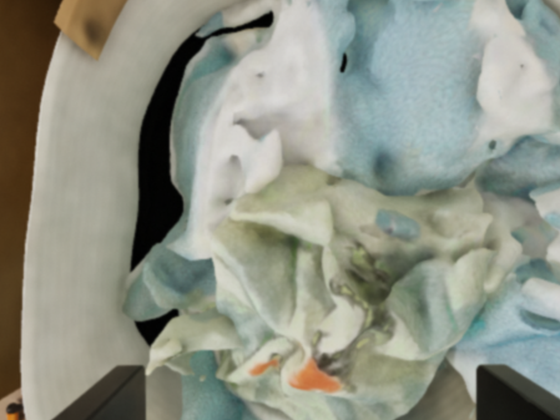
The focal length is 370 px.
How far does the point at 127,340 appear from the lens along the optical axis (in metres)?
0.318

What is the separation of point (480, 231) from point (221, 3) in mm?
285

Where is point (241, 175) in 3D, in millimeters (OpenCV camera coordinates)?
(-25, -22, 241)

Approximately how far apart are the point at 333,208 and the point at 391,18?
0.125m

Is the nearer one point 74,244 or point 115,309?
point 74,244

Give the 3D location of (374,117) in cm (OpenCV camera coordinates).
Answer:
(6.0, -5.7, 23.4)

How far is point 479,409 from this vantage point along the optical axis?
0.297 ft

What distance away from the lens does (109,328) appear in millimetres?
297

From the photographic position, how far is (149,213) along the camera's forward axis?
13.81 inches

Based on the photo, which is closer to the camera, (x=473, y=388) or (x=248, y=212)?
(x=248, y=212)

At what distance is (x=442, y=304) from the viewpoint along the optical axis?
0.197 m

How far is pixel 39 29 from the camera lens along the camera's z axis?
44.1 cm

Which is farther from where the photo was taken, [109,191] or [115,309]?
[115,309]

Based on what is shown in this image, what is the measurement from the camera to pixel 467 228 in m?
0.206

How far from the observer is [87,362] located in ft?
0.855

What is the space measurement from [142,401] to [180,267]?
0.214 m

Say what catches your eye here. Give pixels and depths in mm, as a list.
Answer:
- pale green cloth [354,276]: 221 mm

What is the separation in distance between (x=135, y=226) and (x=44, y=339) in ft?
0.449
